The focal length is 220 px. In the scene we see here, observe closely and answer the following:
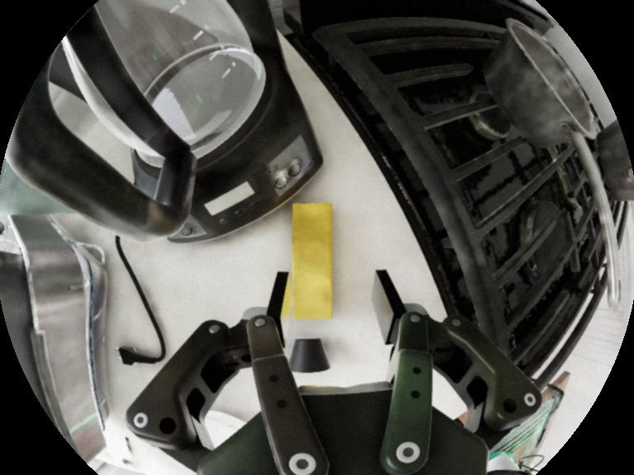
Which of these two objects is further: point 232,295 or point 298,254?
point 232,295

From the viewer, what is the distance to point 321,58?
200 mm

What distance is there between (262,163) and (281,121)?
3.4 centimetres

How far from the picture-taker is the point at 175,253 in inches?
7.14

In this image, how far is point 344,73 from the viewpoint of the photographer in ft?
0.65

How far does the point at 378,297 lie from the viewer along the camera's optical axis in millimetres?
116

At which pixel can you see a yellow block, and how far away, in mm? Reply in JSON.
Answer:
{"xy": [311, 231], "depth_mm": 155}

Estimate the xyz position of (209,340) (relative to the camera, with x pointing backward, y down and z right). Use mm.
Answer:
(-72, 39, -41)

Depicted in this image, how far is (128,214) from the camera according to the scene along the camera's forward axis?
2.51 inches

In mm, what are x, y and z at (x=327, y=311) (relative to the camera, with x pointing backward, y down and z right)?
(-151, 52, 7)

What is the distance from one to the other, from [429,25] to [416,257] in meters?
0.29

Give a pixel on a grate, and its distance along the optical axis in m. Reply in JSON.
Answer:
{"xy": [433, 181], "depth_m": 0.151}

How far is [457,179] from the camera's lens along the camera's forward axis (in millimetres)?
148

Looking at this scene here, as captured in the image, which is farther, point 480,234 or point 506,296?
point 506,296

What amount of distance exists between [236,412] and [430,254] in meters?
0.25

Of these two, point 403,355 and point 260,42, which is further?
point 260,42

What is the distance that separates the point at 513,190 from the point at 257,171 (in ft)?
1.04

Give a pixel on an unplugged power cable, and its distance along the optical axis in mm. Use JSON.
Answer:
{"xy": [130, 355], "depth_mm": 160}

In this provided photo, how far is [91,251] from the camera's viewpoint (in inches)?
7.14

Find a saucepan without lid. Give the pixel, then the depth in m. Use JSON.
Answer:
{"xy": [544, 130], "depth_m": 0.118}

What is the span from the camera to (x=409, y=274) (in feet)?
0.59
